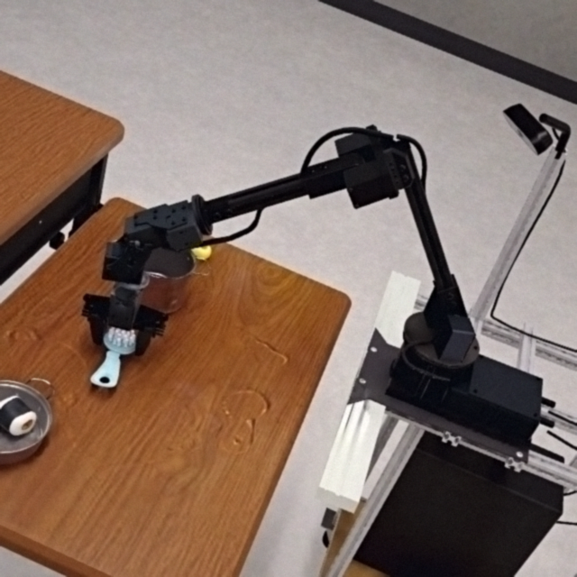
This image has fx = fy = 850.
> Let me know the depth of the point at 66,320.
A) 1.906 m
B) 5.905 m
C) 3.354 m
D) 1.082 m
D)
> Distance between the point at 417,472 and the point at 180,206 please
A) 1.004 m
B) 0.643 m
B)
> How far is the point at 553,149 from where the picture was taken?
A) 0.741 m
B) 1.127 m
C) 0.321 m
D) 0.488 m
B)
> Find out if the light blue brush located at 128,343 is farther than 0.8 m from the camera
A) Yes
B) No
A)
> Looking from the camera, how much further away is the point at 417,472 than the point at 180,206?
A) 0.408 m
B) 0.282 m
A)
> What's the depth to the point at 152,571?
A) 0.843 m
B) 0.424 m
C) 0.213 m
D) 0.107 m
A)
> Camera-to-point at 5,473 range?
A) 1.920 m
B) 0.881 m
C) 0.186 m
D) 0.404 m
B)
